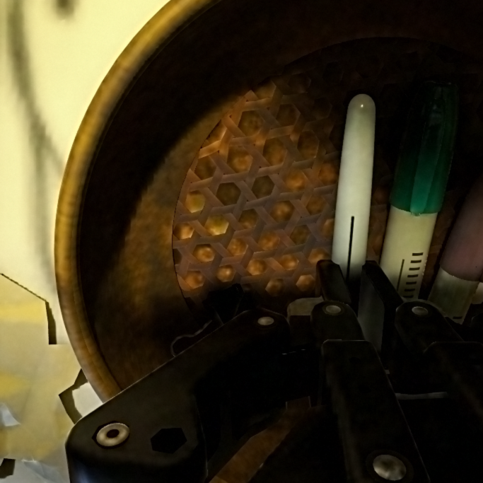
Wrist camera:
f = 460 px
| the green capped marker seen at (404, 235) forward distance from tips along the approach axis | 0.03 m |
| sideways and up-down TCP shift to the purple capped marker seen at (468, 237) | 0.06 m to the right; 0.01 m up |
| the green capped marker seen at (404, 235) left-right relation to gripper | right |
